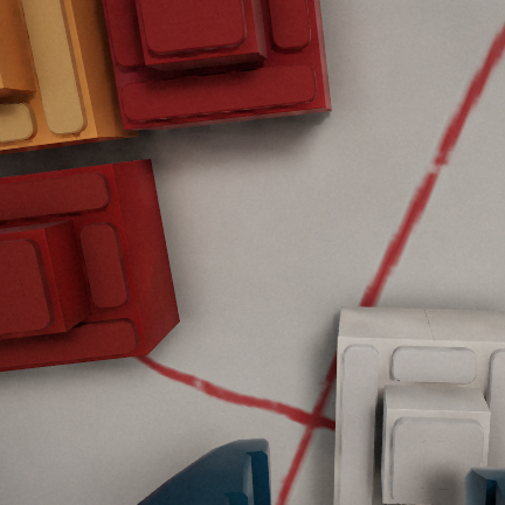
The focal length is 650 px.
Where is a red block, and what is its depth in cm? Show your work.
Location: (99, 234)
Edge pixels: (38, 173), (63, 364)
Size in the image = √((63 − 38)² + (364 − 173)²) = 193 px
Physical size ≈ 3.1 cm
Distance from the camera = focal length × physical size ÷ size in the image = 650 × 3.1 ÷ 193 = 10.4 cm
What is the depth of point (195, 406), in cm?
13.1
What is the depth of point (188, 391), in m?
0.131
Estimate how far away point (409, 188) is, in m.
0.122
